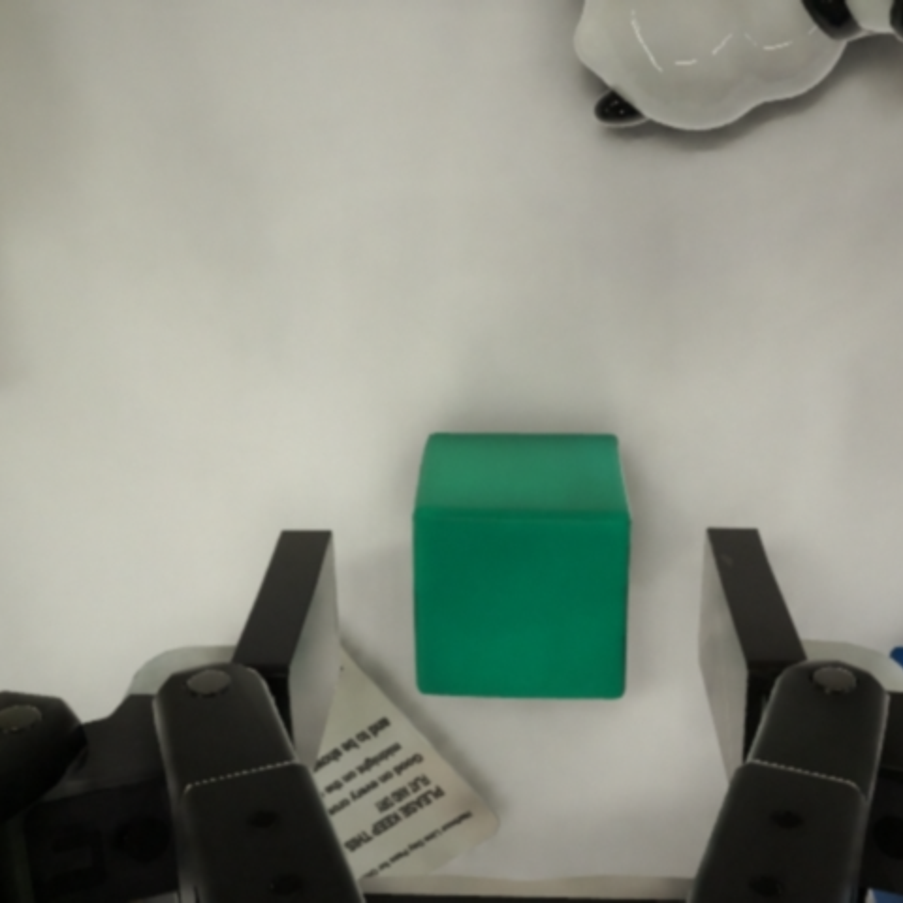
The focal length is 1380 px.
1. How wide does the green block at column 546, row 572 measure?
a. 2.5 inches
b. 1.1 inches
b.
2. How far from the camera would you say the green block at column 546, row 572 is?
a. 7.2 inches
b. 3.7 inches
a.
